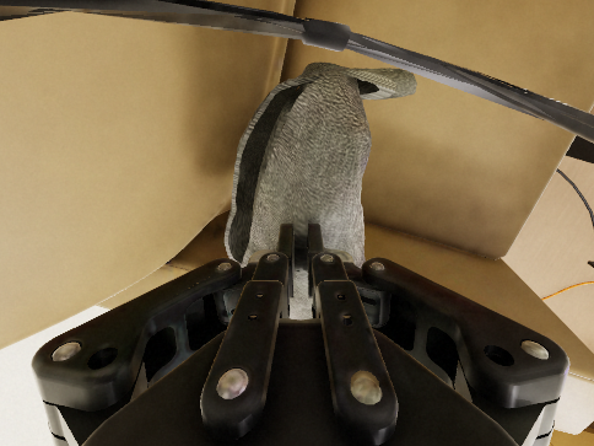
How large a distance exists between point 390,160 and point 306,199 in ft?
1.232

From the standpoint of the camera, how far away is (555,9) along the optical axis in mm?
344

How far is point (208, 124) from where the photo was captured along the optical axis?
270 mm

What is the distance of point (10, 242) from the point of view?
0.198 m

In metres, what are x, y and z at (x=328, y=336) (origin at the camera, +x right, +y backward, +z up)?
(0.008, -0.072, -0.025)

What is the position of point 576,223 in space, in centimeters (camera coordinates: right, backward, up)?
(97.8, -97.4, 1.9)

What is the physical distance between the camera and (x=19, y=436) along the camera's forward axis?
0.502 metres

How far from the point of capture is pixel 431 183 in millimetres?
489

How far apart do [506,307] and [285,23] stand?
20.42 inches

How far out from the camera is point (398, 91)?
0.635ft

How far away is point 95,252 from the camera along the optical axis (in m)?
0.249

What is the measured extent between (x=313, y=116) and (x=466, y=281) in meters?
0.429

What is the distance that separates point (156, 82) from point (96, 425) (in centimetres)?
22.3

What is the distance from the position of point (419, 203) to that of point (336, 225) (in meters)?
0.414

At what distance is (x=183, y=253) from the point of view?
366mm

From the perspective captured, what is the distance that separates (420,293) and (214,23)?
3.60 inches

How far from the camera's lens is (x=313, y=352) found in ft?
0.249

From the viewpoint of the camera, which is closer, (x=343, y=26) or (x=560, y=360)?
(x=343, y=26)

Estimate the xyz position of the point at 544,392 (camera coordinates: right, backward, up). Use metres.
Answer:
(0.056, -0.069, -0.036)
